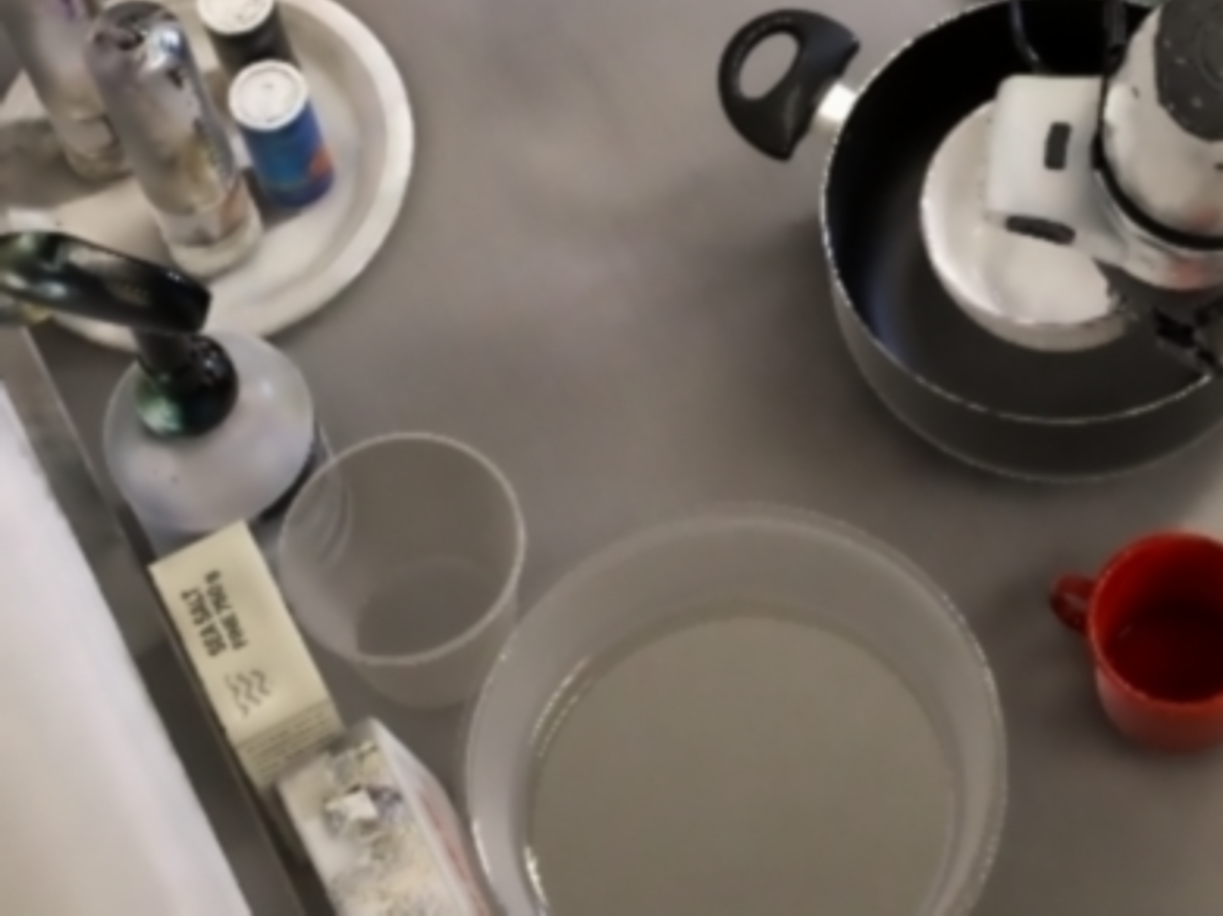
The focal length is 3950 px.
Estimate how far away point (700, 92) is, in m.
2.141
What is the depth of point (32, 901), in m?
0.812
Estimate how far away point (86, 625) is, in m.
1.591
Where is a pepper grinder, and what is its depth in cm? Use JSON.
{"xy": [217, 230], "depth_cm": 205.0}
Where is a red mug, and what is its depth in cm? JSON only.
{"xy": [1186, 647], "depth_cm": 196.8}
